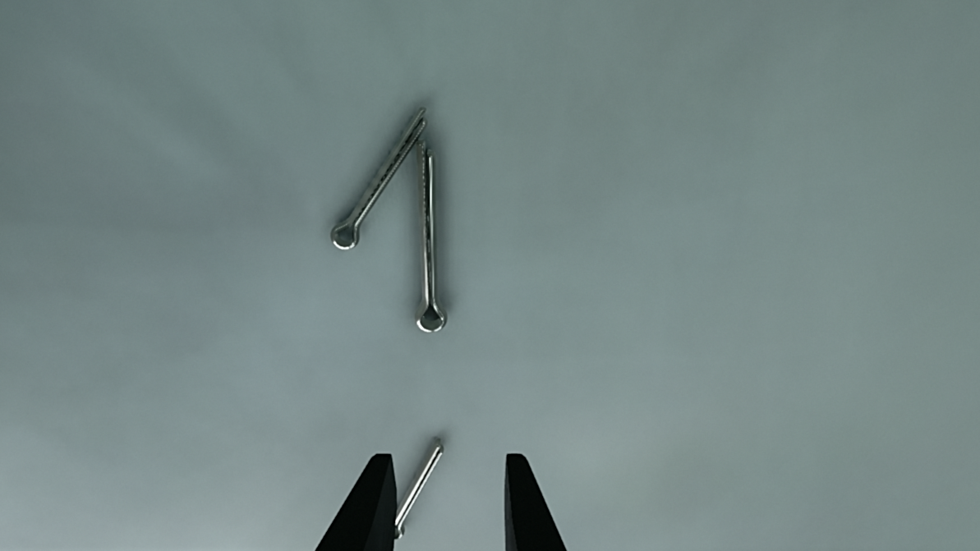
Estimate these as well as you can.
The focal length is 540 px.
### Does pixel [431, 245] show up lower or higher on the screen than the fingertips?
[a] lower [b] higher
b

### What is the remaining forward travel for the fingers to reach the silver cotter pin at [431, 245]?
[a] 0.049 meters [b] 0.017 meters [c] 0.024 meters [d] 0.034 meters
a

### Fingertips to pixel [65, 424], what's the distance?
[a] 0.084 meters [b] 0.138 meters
b

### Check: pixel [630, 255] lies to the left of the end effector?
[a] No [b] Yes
a

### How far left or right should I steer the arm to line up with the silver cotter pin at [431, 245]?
Left by 0.006 meters

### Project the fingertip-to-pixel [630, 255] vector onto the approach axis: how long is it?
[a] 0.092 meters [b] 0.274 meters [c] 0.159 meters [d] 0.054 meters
d

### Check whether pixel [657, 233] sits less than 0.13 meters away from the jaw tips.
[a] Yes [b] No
a

